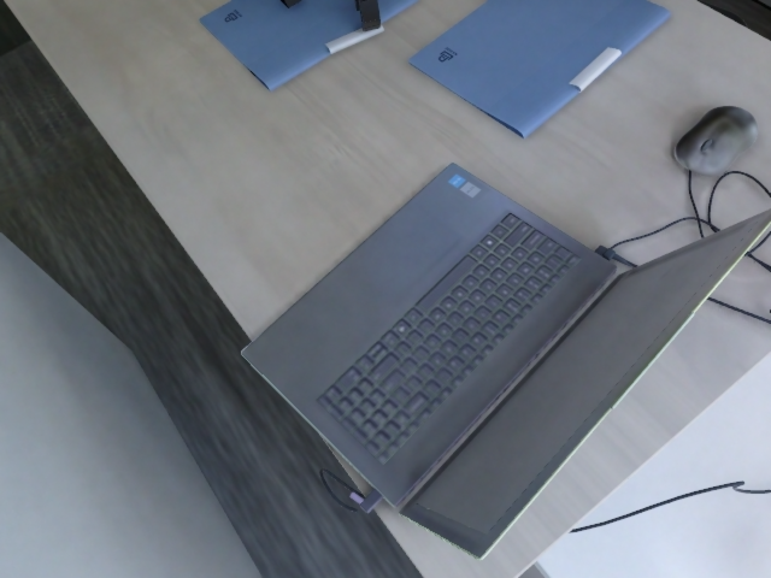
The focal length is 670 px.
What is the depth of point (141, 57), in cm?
106.6
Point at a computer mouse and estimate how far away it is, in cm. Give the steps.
Position in the image: (729, 127)
Edge pixels: (688, 169), (747, 110)
Size in the image = √((747 − 688)² + (169 − 110)²) = 83 px
Real size ≈ 10.8 cm
Depth = focal length × real size ÷ size in the image = 670 × 10.8 ÷ 83 = 87.2 cm
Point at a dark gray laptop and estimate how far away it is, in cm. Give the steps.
Position in the image: (364, 373)
Edge pixels: (318, 431), (526, 208)
Size in the image = √((526 − 318)² + (431 − 208)²) = 305 px
Real size ≈ 35.9 cm
Depth = focal length × real size ÷ size in the image = 670 × 35.9 ÷ 305 = 78.9 cm
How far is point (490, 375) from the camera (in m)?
0.702
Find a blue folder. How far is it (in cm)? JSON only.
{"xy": [515, 80], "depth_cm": 93.0}
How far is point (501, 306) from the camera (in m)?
0.741
